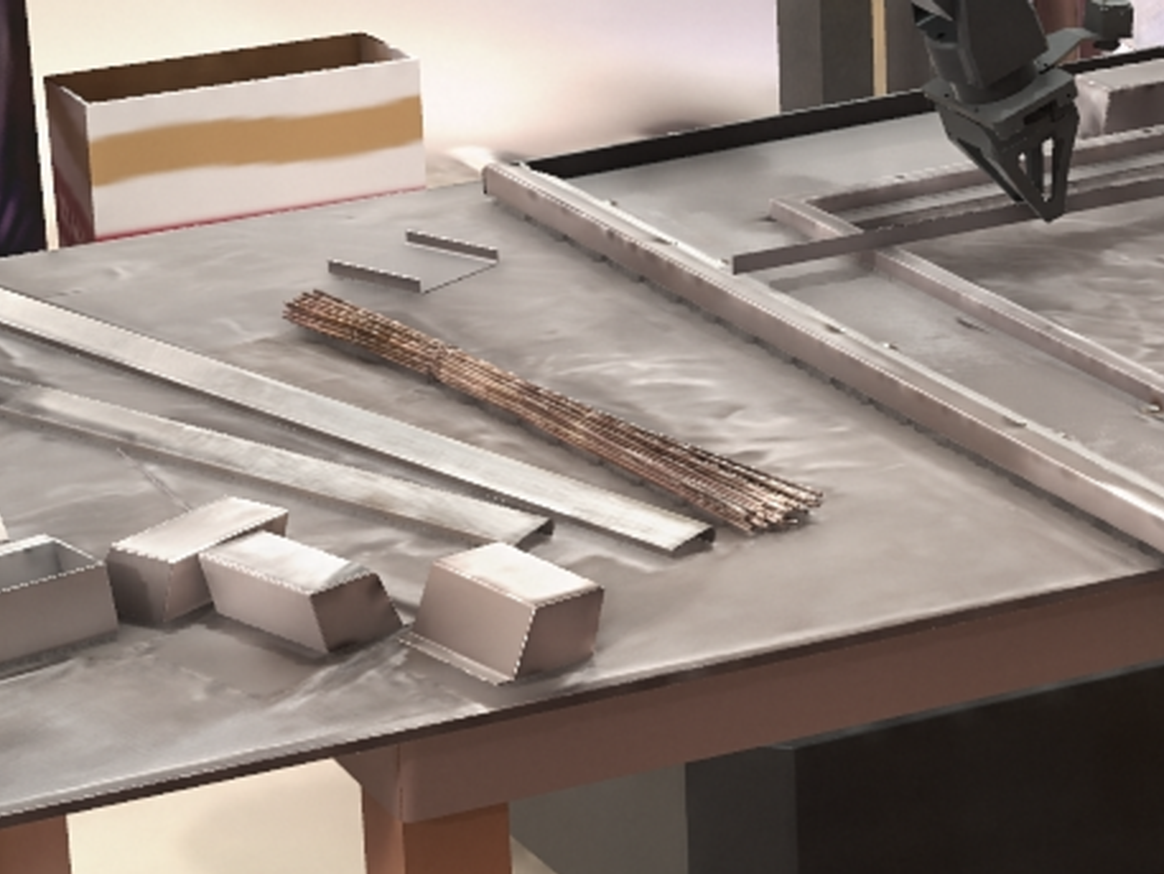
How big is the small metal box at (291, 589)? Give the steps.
Actual size ≈ 11.9 cm
Edges: (198, 555), (396, 629)
Size in the image = √((396 - 198)² + (629 - 555)²) = 211 px
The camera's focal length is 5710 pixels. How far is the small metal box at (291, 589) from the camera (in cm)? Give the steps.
Depth = focal length × actual size / size in the image = 5710 × 11.9 / 211 = 322.0 cm
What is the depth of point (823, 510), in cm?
333.0
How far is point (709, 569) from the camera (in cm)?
324.3
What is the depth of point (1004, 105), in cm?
370.7
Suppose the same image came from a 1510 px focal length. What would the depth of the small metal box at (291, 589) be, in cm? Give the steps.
Depth = focal length × actual size / size in the image = 1510 × 11.9 / 211 = 85.2 cm
